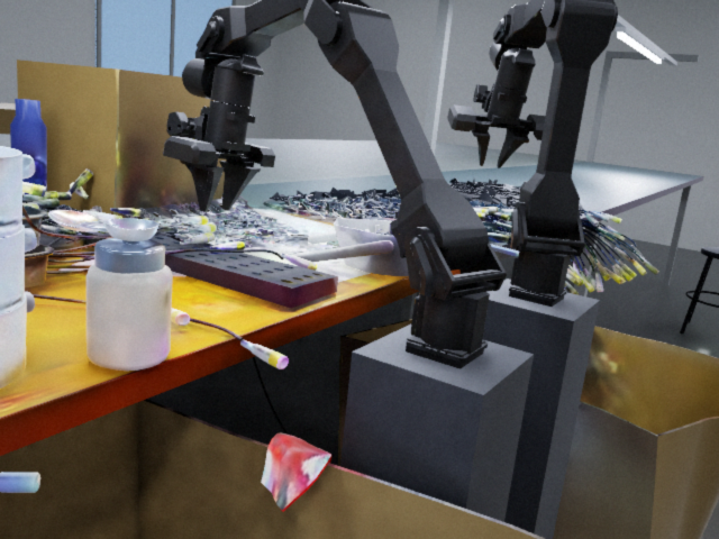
Q: Length of the straight line joining the black tray at <269, 286> and the white bottle at <115, 326>?
A: 252 mm or so.
Q: Nearer to camera: the black tray at <269, 286>, or the white bottle at <115, 326>?
A: That's the white bottle.
Q: So how far away from us is the spot at pixel <682, 512> in this picture?
A: Looks like 1136 mm.
Q: Which is nearer to the camera, would you say: the spot at pixel <529, 20> or the spot at pixel <117, 249>?
A: It looks like the spot at pixel <117, 249> is nearer.
Q: please estimate depth for the spot at pixel <96, 331>
A: That's 541 mm.
